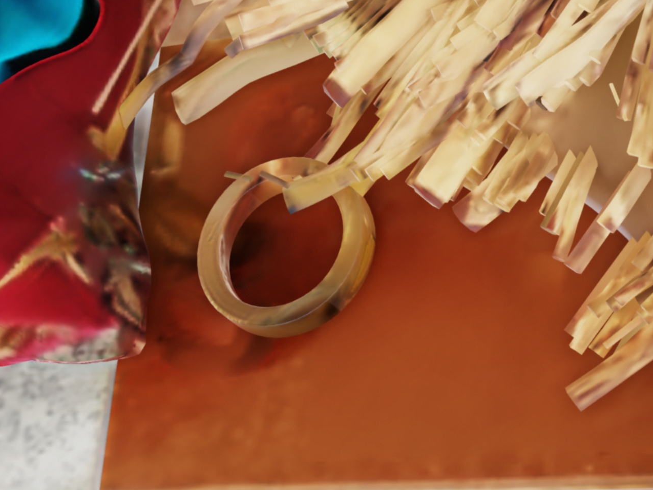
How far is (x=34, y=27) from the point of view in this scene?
0.946 m

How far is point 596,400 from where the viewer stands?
0.794 metres

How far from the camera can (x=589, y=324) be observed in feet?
2.653

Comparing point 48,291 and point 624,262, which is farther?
point 48,291

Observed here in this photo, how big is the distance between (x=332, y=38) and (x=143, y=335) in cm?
17.5

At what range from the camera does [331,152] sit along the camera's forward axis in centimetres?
90.4

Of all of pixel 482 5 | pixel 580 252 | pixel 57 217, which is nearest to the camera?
pixel 580 252

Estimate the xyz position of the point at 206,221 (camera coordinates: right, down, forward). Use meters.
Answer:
(-0.059, -0.012, 0.916)

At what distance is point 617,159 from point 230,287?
0.704ft

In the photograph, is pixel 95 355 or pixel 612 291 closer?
pixel 612 291

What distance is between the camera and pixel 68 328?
938mm

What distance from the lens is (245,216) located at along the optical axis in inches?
36.40

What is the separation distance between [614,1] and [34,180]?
31.6 cm

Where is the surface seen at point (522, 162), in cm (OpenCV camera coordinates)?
(8.9, -3.7, 84.2)

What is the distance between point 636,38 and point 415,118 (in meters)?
0.129

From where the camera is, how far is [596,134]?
31.62 inches

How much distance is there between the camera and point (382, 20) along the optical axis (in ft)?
2.880

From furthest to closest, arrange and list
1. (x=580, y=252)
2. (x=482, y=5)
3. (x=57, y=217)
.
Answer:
(x=57, y=217) > (x=482, y=5) > (x=580, y=252)

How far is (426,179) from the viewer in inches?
33.48

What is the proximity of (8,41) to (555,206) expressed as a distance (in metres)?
0.307

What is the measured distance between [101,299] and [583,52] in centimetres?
28.9

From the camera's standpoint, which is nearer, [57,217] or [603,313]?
[603,313]

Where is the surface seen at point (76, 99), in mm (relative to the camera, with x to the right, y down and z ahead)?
(-128, -75, 950)
